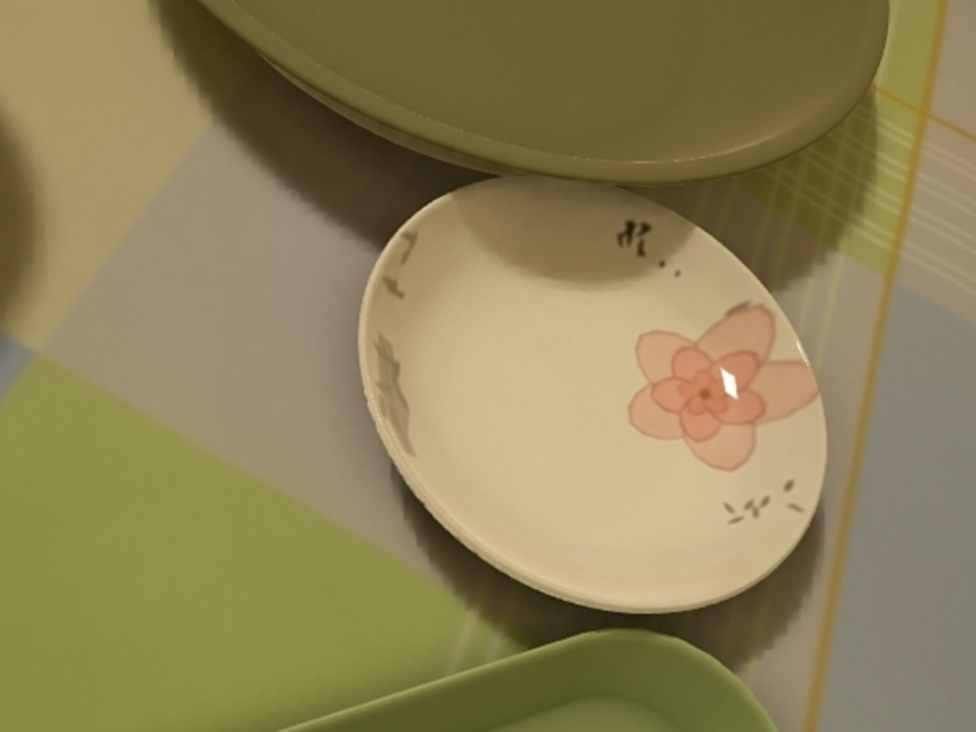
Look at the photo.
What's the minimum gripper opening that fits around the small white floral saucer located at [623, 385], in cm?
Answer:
Around 10.0 centimeters
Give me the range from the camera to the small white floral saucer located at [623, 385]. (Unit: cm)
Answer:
Around 23.2 centimeters
